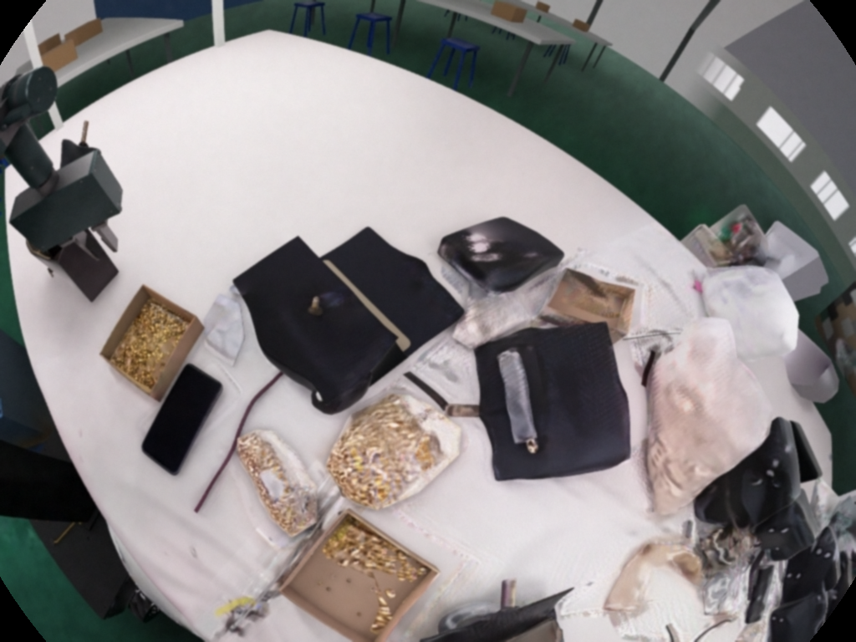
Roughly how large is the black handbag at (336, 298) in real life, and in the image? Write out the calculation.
Real size ≈ 25.7 cm
Edge pixels: (289, 240), (393, 368)
Size in pixels = √((393 - 289)² + (368 - 240)²) = 165 px
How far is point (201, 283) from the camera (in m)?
0.519
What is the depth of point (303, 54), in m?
1.081
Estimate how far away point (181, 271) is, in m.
0.520
